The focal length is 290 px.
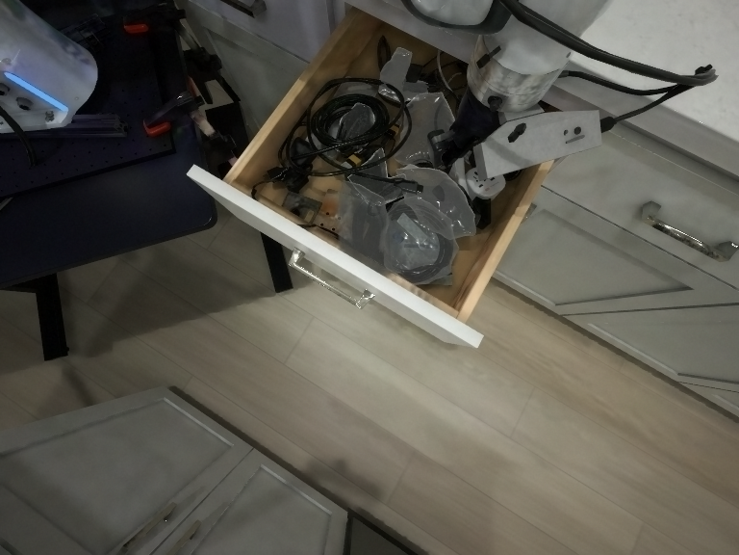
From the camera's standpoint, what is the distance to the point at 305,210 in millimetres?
486

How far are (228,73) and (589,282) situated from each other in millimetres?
1196

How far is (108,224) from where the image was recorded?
1.605 feet

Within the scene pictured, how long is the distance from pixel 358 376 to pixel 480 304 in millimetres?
600

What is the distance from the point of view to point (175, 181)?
50.1 centimetres

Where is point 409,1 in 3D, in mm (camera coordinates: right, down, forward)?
(32, -223, 234)

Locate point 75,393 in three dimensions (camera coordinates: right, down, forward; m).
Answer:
(-1.202, 0.474, 1.183)

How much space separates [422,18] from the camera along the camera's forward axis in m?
0.240

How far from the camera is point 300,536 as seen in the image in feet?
2.721

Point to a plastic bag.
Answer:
(354,209)

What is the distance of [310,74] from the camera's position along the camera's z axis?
46.8 centimetres

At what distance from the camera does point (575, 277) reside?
824mm

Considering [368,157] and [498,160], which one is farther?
[368,157]

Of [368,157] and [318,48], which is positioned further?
[318,48]

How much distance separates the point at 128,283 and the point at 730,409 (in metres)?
2.371

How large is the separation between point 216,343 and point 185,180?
0.904 metres

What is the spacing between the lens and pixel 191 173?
15.83 inches

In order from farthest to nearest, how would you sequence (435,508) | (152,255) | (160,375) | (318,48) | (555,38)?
(152,255) > (160,375) > (435,508) > (318,48) > (555,38)
